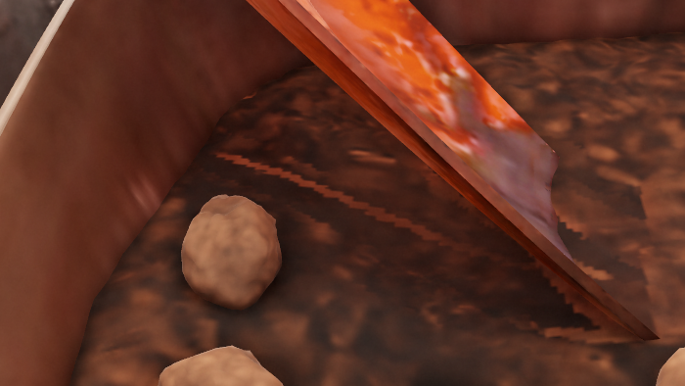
Depth-wise, which is further back, the orange trowel at column 411, row 65 or the soil clod at column 214, row 244? the orange trowel
Would you say point column 394, row 266 sits under 8.6 centimeters away from the camera? (yes/no) no
Looking at this photo, what's the depth of point column 571, row 207? roughly 17.7 centimeters
Depth estimate for point column 364, row 334, please. roughly 14.5 centimeters
Which is more close to camera, point column 583, row 63 or point column 666, row 295? point column 666, row 295
What's the distance to point column 458, row 277 from the camera position? roughly 16.1 centimeters
What's the range from the camera to point column 169, row 122? roughly 18.4 centimeters
